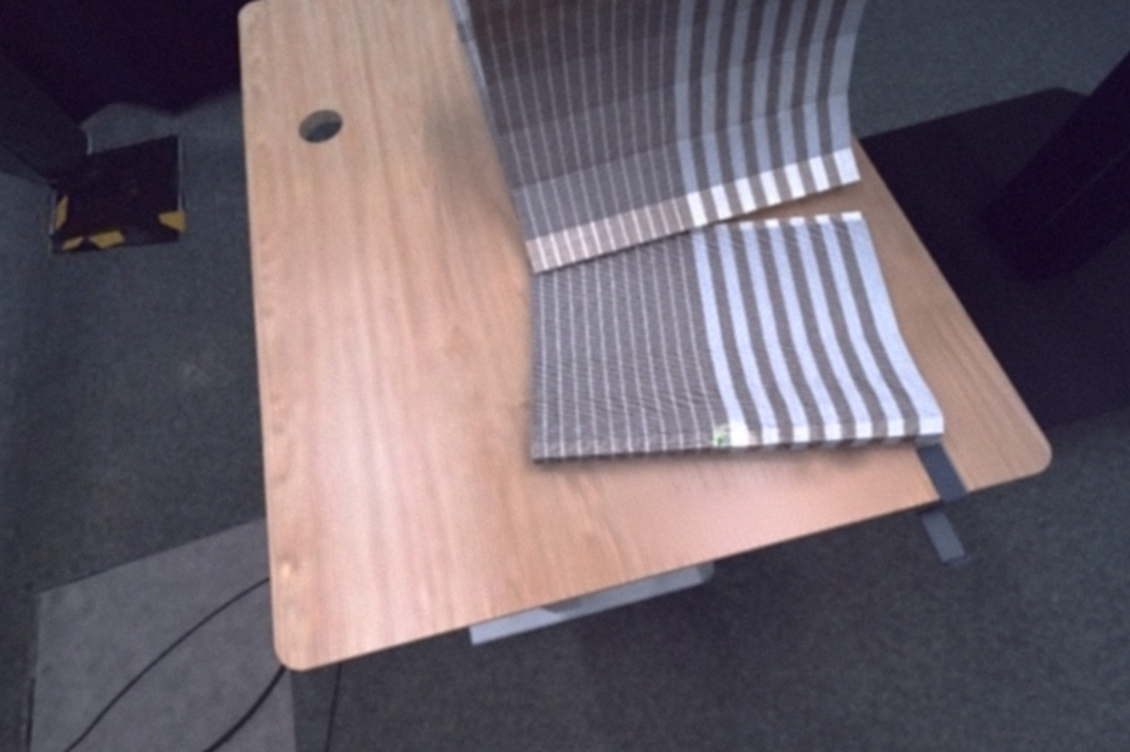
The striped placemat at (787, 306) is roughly 30.3 centimeters across.
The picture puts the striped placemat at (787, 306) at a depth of 45.4 centimeters.
